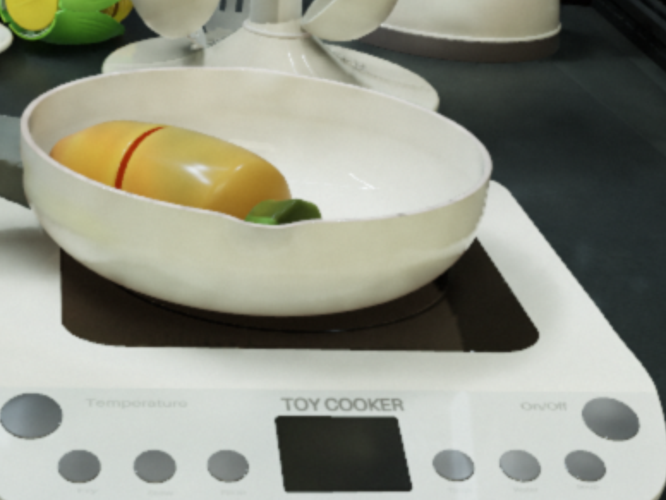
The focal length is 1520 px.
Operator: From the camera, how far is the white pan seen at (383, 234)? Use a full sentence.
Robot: The distance from the camera to the white pan seen at (383, 234) is 34.0cm.
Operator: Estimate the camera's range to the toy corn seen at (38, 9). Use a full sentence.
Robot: The z-distance from the camera to the toy corn seen at (38, 9) is 65.2cm.
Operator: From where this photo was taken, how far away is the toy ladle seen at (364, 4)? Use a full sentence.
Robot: The toy ladle seen at (364, 4) sits 59.5cm from the camera.
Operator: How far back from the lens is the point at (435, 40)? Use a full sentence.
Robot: The distance from the camera to the point at (435, 40) is 72.9cm.
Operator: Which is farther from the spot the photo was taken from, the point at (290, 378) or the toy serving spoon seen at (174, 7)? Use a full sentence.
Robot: When the point at (290, 378) and the toy serving spoon seen at (174, 7) are compared by camera distance, the farther is the toy serving spoon seen at (174, 7).
